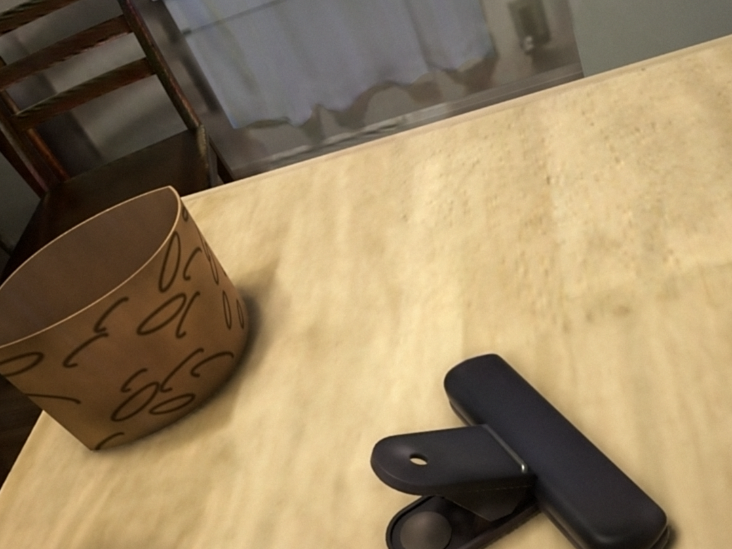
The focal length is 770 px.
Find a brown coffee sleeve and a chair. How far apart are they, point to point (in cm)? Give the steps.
Brown coffee sleeve: pixel (109, 282), depth ~ 33.1 cm
Chair: pixel (149, 167), depth ~ 168.5 cm
Offset across the image ~ 54.1 cm
Depth offset = 168.5 - 33.1 = 135.4 cm
Total distance = sqrt(offset across the image**2 + depth offset**2) = sqrt(54.1**2 + 135.4**2) = 145.8 cm
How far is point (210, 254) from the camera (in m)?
0.310
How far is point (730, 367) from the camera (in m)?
0.227
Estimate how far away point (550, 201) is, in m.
0.318
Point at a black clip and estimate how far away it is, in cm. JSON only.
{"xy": [510, 428], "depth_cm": 22.2}
